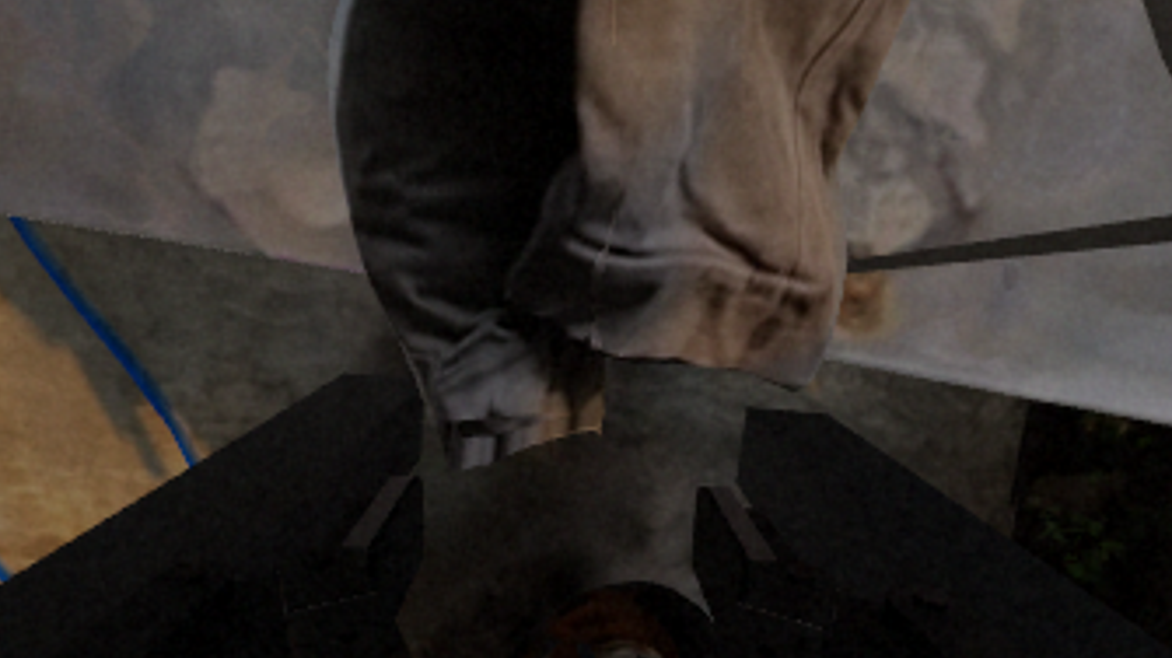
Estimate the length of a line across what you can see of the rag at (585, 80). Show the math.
Actual size ≈ 15.1 cm
Edge pixels: (328, 80), (878, 80)
Apparent size = 878 - 328 = 550 px
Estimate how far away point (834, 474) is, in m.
0.79
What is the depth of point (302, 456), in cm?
70.2
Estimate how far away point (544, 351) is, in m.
0.20
